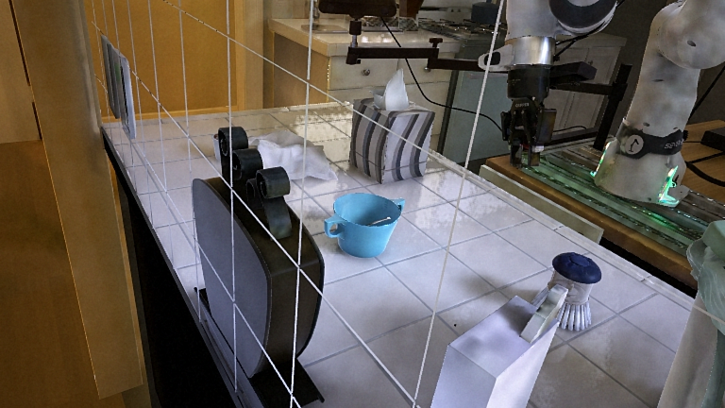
### Next, the distance between the box seen at (484,368) and the light blue cup seen at (371,205). A rough figure will do. Don't use digits.
forty-five centimetres

### Work out how far the light blue cup seen at (371,205) is from the camera's viewpoint. A rough figure will do. Don't use digits.
seventy-four centimetres

### Can you see whether the spot at (470,349) or the spot at (525,226) is farther from the camera?
the spot at (525,226)

